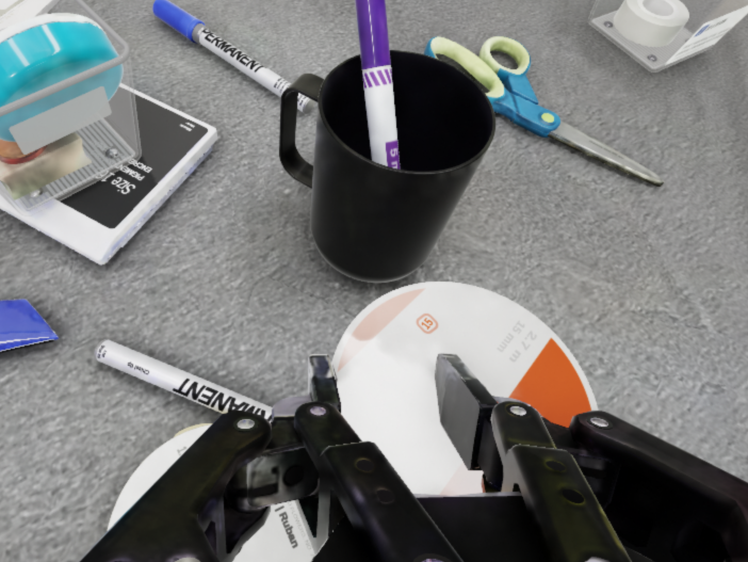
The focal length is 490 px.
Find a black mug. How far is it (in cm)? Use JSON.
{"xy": [363, 223], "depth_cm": 24.2}
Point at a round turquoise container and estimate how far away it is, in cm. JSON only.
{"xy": [29, 59], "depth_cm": 21.4}
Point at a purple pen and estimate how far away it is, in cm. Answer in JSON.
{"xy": [375, 108], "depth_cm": 23.7}
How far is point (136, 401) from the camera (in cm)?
26.0
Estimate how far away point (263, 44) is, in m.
0.403
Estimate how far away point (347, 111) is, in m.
0.265
